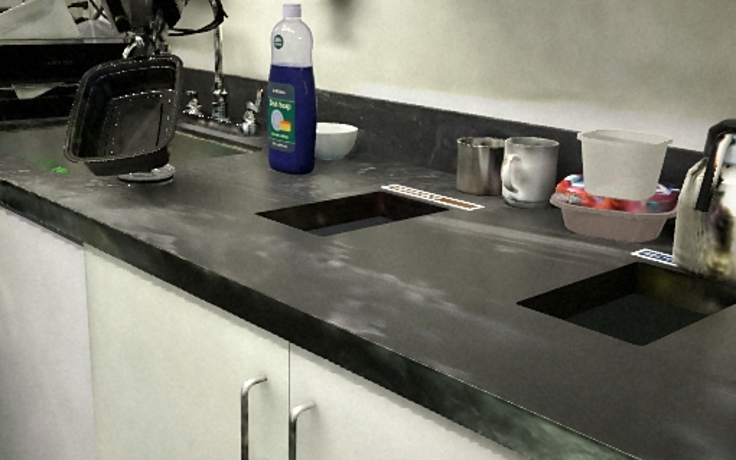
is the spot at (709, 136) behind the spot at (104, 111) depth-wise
no
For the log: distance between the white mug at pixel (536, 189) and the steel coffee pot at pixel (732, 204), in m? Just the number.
0.35
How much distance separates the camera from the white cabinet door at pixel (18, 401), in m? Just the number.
1.51
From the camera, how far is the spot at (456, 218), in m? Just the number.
1.22
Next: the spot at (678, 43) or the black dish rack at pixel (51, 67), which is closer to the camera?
spot at (678, 43)
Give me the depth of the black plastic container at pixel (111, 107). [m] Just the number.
1.36
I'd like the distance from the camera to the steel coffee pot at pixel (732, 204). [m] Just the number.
0.95
